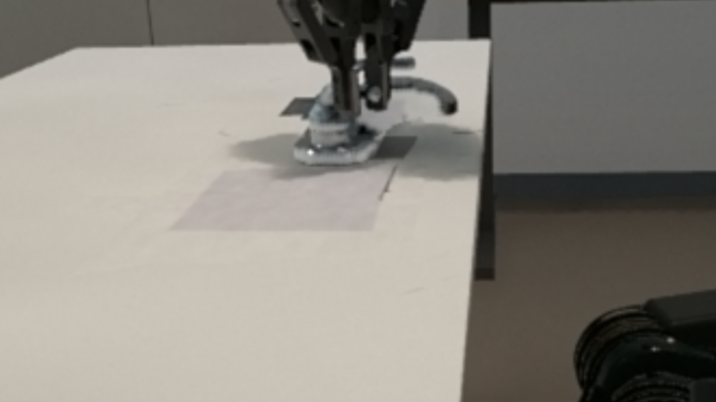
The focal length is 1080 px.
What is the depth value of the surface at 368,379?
Around 50.5 cm.
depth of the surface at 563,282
It's about 261.1 cm away.
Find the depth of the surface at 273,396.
I'd estimate 49.3 cm.
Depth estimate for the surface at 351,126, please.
It's roughly 92.6 cm from the lens.
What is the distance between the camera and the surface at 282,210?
Looks like 77.3 cm.
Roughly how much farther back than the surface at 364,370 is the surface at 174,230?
22.7 cm behind.
